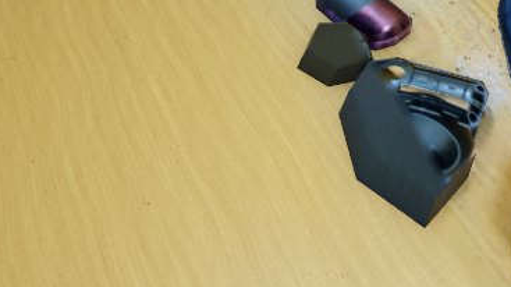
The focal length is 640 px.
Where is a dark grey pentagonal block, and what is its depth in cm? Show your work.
Position in the image: (330, 50)
Opposite edges: (321, 81), (353, 27)
Apparent size = √((353 - 321)² + (81 - 27)²) = 63 px
Actual size ≈ 4.0 cm
Depth = focal length · actual size / apparent size = 640 · 4.0 / 63 = 40.6 cm
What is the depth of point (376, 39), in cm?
39.6
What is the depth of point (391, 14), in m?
0.404
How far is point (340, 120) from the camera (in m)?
0.367
